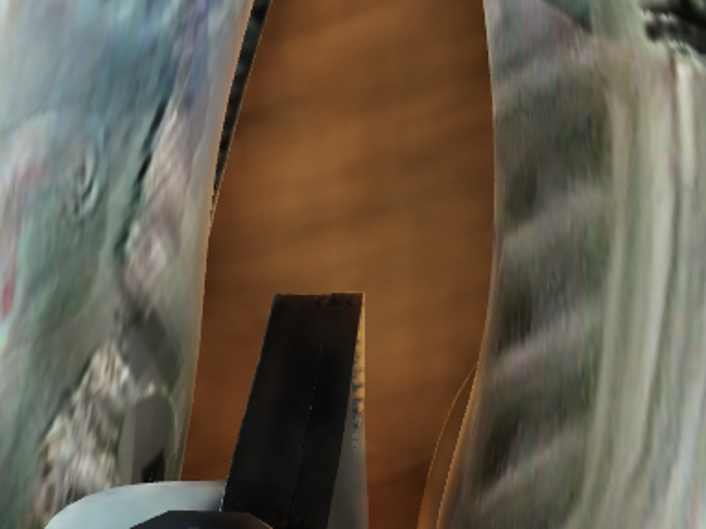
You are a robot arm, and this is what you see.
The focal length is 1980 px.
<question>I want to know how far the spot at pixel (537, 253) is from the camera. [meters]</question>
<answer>0.142m from the camera.</answer>
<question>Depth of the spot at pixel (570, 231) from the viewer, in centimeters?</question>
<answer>Close to 13.8cm.</answer>
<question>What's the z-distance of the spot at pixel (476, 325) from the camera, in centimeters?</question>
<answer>23.7cm or so.</answer>
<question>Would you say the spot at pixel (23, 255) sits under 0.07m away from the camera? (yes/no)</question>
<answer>No.</answer>
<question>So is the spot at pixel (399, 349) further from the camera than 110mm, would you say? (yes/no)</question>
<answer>Yes.</answer>
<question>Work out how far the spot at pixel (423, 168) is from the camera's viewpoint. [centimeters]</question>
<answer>About 22.5cm.</answer>
